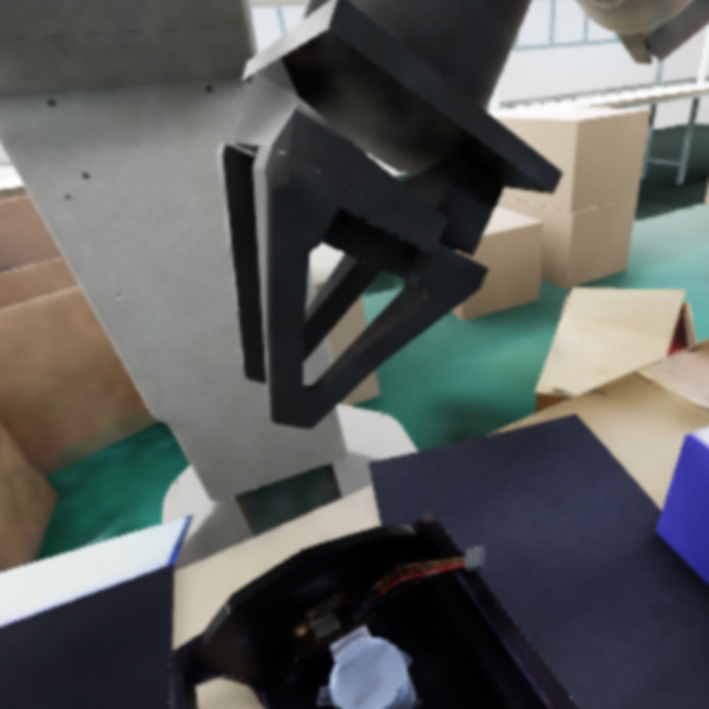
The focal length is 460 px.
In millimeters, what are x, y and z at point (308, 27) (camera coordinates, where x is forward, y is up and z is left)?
(110, 65, 5)

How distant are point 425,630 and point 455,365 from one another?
1.69 metres

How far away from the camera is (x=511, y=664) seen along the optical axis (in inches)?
5.83

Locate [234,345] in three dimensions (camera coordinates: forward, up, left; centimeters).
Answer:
(48.4, -0.3, 9.9)

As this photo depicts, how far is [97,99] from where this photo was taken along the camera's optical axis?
39.2 centimetres

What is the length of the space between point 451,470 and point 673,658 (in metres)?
0.17

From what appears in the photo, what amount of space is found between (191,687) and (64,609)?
0.15 m

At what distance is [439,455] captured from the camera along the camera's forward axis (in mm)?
325

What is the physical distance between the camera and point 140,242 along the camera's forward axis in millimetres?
433

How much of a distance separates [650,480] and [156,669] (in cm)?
30.2

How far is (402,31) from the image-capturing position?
0.12 m

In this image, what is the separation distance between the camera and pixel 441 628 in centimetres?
20.1

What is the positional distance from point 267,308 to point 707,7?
1.729 ft

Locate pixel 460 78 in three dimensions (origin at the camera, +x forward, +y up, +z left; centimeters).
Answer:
(12.8, 6.9, -3.2)

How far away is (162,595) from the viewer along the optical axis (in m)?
0.27

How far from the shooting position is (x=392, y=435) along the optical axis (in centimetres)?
94.1

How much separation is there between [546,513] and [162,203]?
375 mm

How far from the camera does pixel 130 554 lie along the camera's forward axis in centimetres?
31.6
